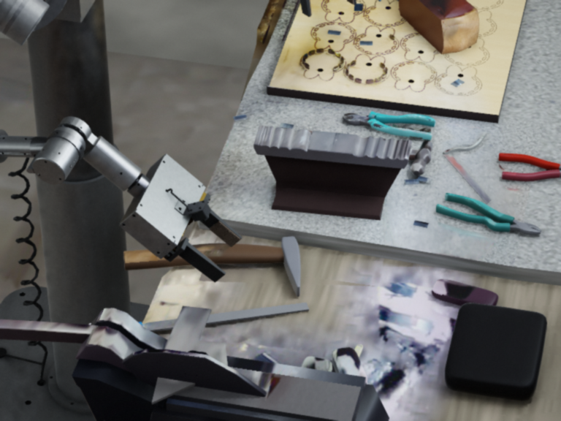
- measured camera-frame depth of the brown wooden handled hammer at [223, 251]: 3.2 metres.
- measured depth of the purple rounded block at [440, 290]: 3.1 metres.
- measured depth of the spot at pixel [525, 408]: 2.9 metres.
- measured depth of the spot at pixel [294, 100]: 3.5 metres.
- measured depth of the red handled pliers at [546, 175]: 3.3 metres.
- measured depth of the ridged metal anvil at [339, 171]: 3.3 metres.
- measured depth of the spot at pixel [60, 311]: 3.7 metres.
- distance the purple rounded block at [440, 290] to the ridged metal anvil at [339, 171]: 0.3 metres.
